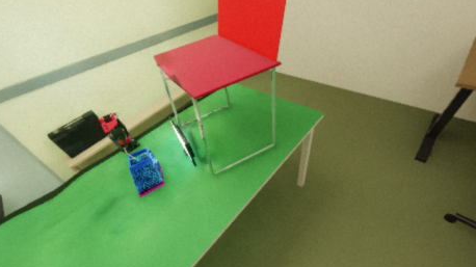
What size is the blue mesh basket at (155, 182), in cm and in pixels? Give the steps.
True size ≈ 21.0 cm
Edge pixels: (138, 150), (153, 190)
Size in pixels = √((153 − 138)² + (190 − 150)²) = 43 px
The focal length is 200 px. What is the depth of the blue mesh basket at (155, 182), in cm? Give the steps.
Distance = focal length × true size / size in pixels = 200 × 21.0 / 43 = 97.7 cm
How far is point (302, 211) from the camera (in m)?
1.552
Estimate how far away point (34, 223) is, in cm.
99.3
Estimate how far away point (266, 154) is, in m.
1.048
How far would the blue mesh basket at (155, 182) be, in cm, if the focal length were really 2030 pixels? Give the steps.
Distance = focal length × true size / size in pixels = 2030 × 21.0 / 43 = 991.4 cm
